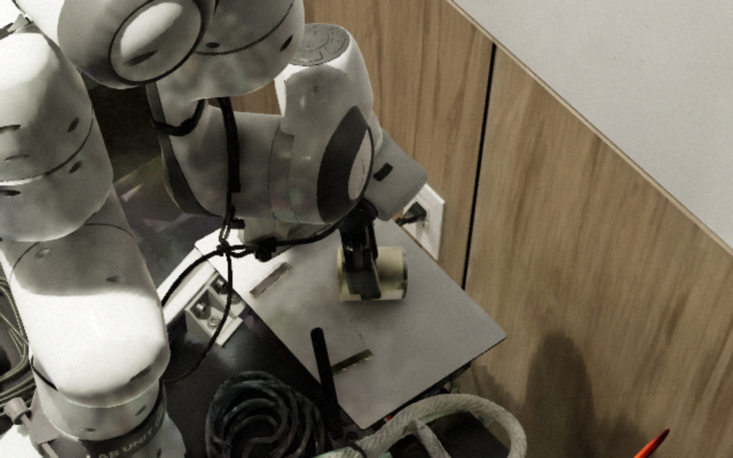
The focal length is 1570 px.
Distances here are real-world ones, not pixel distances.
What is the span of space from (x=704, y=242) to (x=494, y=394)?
2.475ft

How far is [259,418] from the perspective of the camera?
1641 mm

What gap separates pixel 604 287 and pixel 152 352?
91.5 centimetres

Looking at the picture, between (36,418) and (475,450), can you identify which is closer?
(36,418)

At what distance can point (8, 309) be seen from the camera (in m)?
1.74

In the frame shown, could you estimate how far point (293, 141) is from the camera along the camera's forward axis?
4.500ft

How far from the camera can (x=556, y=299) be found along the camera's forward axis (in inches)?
84.14

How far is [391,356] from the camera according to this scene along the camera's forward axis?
164.9 cm

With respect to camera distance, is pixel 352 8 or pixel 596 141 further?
pixel 352 8

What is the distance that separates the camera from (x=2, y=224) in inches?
45.73

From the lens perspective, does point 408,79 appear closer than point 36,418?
No

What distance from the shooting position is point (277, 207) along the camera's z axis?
1.39 m

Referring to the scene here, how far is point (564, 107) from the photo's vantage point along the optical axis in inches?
73.77

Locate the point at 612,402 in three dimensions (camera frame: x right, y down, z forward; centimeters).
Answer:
(33.8, 23.9, 215.6)

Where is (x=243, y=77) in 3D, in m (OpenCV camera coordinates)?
(-0.094, -0.116, 1.192)

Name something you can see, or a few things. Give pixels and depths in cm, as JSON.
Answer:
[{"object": "grey cable coil", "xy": [225, 394], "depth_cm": 164.1}]

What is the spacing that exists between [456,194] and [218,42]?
1.10 meters

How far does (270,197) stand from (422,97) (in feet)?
2.66
